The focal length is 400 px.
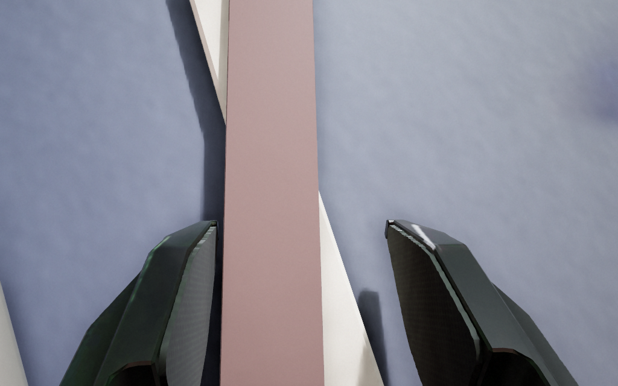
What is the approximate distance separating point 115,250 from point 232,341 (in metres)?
0.048

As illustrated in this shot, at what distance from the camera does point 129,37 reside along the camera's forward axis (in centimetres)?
13.2

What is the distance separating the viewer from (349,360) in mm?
102

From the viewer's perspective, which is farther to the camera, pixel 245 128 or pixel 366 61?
pixel 366 61

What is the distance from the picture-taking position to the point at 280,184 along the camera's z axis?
0.103 metres

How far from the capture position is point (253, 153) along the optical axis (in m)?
0.104

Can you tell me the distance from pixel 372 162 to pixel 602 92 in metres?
0.092

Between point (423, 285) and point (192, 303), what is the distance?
46 mm

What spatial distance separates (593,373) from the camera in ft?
0.389

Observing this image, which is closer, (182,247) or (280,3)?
(182,247)

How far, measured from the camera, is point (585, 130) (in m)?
0.140

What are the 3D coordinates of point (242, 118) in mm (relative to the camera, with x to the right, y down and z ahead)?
(-18, -20, 107)

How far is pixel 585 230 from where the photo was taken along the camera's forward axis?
0.130 meters

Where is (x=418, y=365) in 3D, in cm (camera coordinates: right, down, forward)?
(2.4, 3.7, 8.6)

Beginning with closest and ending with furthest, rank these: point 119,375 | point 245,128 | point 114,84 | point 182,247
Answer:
point 119,375 < point 182,247 < point 245,128 < point 114,84

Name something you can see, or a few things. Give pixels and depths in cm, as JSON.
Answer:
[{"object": "dusty-pink strip", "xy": [265, 33], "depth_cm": 11.5}]

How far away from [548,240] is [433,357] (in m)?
0.076

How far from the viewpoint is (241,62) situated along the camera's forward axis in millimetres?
111
